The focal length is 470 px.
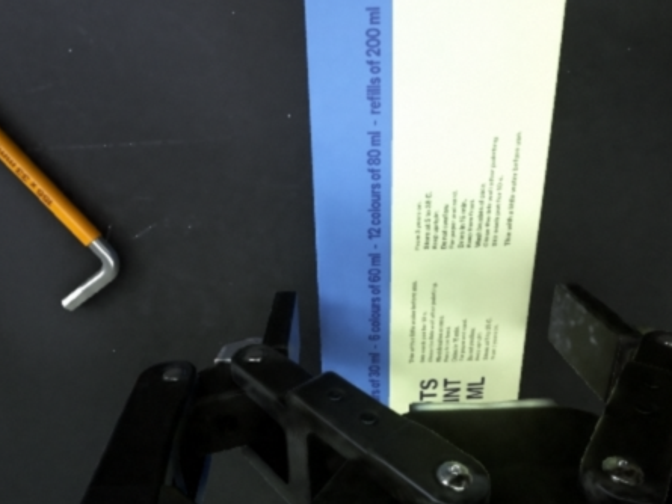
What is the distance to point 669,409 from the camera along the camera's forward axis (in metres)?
0.085

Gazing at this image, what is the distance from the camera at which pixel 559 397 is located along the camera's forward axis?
226 millimetres

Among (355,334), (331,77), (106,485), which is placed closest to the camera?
(106,485)

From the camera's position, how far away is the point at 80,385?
0.718 feet

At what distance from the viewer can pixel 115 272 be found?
7.64 inches

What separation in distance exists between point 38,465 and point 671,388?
0.882 ft

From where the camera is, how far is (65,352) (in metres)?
0.213

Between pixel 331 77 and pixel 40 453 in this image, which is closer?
pixel 331 77

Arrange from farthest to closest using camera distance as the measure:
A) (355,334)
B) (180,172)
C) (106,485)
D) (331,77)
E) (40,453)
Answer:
(40,453) → (180,172) → (355,334) → (331,77) → (106,485)

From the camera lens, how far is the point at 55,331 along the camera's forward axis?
0.686ft

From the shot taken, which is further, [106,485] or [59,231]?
[59,231]

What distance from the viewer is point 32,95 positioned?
176 mm

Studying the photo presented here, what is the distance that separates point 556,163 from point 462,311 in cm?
7.6

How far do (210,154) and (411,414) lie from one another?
0.131m

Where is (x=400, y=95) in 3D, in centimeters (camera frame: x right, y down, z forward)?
(1.9, -4.5, 13.7)

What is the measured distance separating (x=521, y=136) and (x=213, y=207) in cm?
11.8

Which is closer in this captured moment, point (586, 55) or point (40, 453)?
point (586, 55)

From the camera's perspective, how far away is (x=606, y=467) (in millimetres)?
72

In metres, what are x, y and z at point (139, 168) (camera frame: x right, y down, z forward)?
(-0.077, -0.033, 0.186)

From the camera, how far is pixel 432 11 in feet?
0.427

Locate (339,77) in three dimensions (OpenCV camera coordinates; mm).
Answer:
(1, -50, 135)

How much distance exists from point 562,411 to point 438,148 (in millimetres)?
80

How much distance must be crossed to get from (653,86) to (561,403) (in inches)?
5.66
